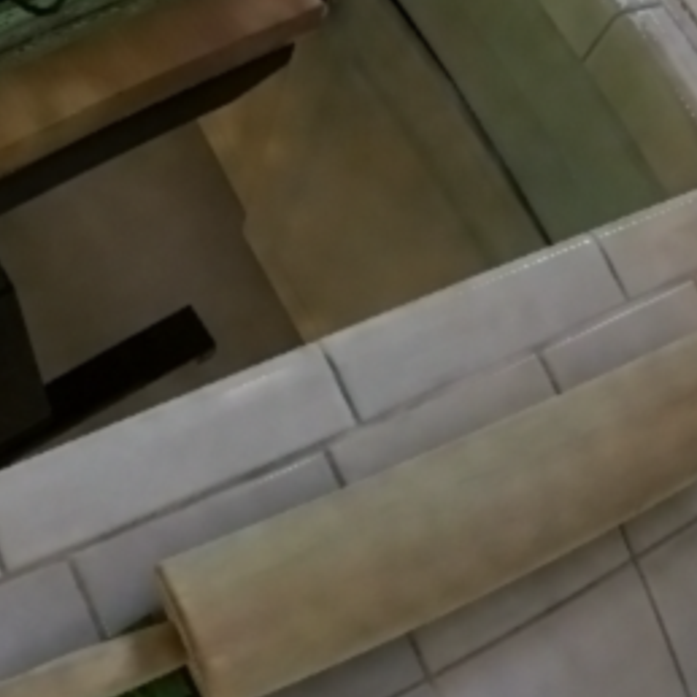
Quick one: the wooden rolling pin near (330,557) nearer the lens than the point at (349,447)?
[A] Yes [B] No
A
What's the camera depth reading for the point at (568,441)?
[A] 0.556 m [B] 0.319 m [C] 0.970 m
B
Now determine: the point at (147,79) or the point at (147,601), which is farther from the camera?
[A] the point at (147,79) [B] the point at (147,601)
A
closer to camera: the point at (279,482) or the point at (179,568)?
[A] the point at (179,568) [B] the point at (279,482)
A
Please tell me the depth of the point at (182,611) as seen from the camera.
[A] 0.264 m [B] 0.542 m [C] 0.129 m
A
